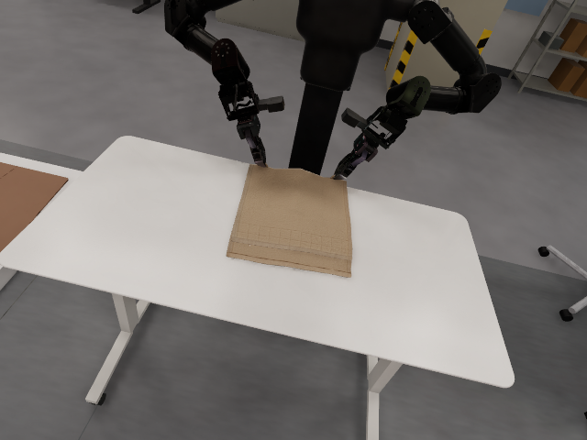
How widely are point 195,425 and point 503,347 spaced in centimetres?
107.9

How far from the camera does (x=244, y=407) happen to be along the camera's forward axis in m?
1.435

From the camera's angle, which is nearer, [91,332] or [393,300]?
[393,300]

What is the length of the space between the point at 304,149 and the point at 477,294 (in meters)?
0.910

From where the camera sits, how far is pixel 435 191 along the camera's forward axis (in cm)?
276.3

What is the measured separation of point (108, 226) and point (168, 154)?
363 mm

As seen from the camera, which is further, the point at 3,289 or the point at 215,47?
the point at 3,289

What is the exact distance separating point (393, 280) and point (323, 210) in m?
0.297

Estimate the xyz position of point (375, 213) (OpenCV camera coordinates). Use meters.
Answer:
(0.260, -0.022, 1.178)

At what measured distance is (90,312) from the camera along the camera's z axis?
159.5 cm

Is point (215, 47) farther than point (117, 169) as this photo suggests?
No

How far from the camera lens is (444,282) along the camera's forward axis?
3.311 feet

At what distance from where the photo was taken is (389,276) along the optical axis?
990mm

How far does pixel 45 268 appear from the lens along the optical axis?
0.821 meters

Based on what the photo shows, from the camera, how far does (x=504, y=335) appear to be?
1.919 m

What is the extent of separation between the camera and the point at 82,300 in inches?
64.09

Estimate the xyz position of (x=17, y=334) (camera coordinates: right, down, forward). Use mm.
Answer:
(-1112, 461, 1472)

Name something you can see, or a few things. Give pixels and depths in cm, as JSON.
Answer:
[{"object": "brown rectangular sheet", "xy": [282, 202], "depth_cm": 111.7}]
